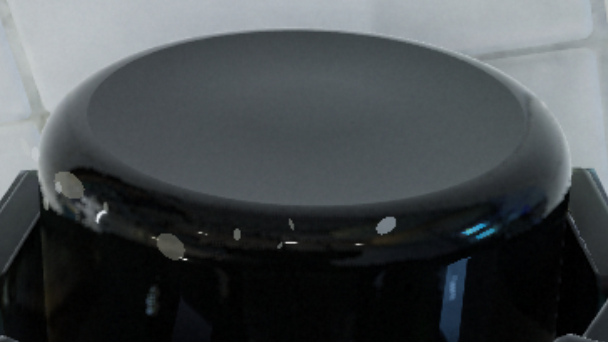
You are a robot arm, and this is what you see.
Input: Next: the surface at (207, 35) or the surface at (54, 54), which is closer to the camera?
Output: surface at (207, 35)
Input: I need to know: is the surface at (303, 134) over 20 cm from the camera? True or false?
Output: false
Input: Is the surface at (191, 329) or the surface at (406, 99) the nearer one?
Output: surface at (191, 329)
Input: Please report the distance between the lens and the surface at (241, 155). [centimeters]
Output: 13.9
